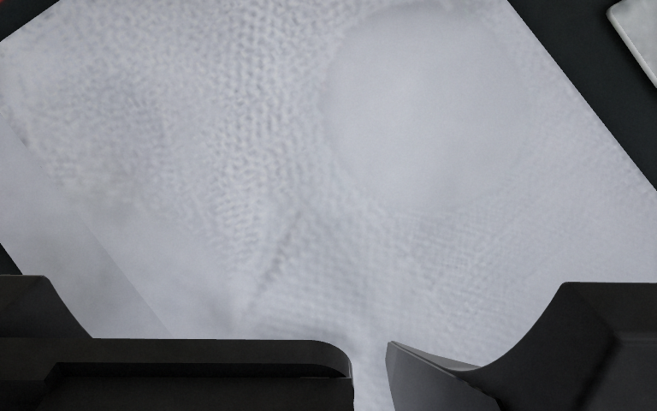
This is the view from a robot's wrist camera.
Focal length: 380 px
- Shift needed to aim at the spot at pixel (96, 139), excluding any forward motion in centimeters? Leave out the unit. Count right and up as positive.
= [-9.5, 7.0]
- To center the spot at pixel (334, 25) on the gripper's axis, what sideways and vertical motion is required in centimeters? Leave out the unit. Count right and up as positive.
= [1.1, 11.4]
- What is the two-direction offset between the gripper axis and the spot at pixel (347, 269) in centimeters? Leave out the unit. Positive means right and up.
= [1.6, 2.0]
- Give the along-axis distance from the fingertip plane to the spot at pixel (96, 139). Give it in centimeters. Leave out the unit.
= 5.6
- Project the fingertip-to-spot at pixel (347, 269) vector onto the approach axis: how long is it in centimeters? Leave out the unit.
= 2.6
